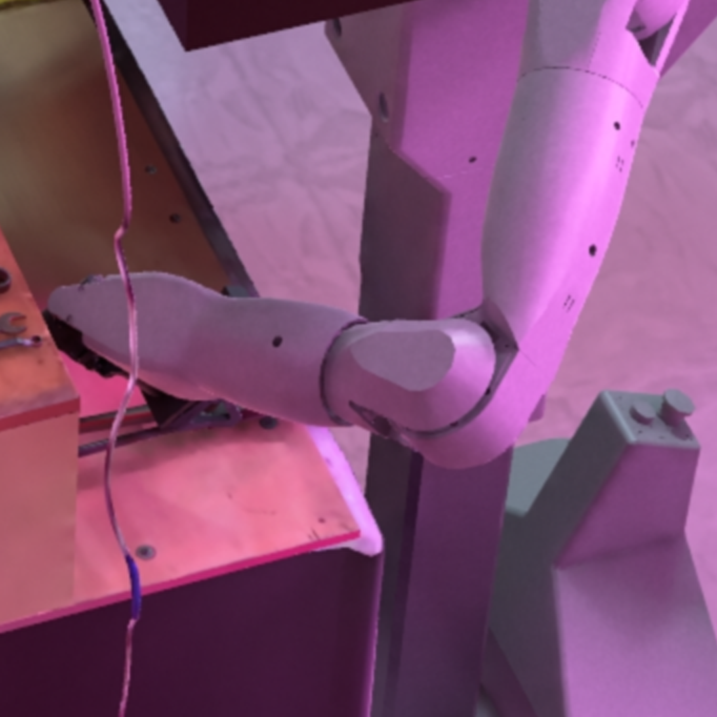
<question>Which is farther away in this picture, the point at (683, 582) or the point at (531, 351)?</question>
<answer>the point at (683, 582)</answer>
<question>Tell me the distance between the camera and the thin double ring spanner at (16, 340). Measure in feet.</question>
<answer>10.9 ft</answer>
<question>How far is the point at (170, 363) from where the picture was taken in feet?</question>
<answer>10.9 ft</answer>
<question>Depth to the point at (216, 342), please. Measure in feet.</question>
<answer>10.8 ft</answer>
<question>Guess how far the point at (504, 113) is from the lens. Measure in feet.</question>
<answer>11.8 ft</answer>
